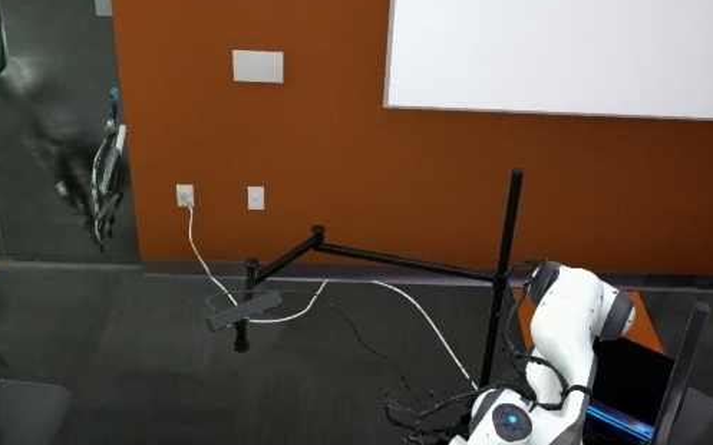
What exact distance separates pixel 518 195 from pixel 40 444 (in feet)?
5.503

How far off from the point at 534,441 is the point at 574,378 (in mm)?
165

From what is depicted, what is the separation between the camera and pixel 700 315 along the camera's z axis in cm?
167.2

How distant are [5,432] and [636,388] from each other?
74.47 inches

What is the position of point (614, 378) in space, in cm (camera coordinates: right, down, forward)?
(67.1, 40.5, 226.8)

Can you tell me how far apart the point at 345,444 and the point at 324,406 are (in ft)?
0.678

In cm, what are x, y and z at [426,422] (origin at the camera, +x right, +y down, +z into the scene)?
(27.8, 78.9, 345.7)

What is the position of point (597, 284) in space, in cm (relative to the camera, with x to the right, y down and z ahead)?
(45.8, 11.9, 165.9)

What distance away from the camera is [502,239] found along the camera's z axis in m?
2.179

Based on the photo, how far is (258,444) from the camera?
3.334 meters

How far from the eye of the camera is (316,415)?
3466mm

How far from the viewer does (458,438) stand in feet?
5.155

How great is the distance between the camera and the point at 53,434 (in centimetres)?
279.1

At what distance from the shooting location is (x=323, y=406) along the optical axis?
11.500 feet

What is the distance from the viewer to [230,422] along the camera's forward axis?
341.8 cm

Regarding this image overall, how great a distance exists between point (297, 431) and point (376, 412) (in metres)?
0.325

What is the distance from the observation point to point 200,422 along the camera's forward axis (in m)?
3.412
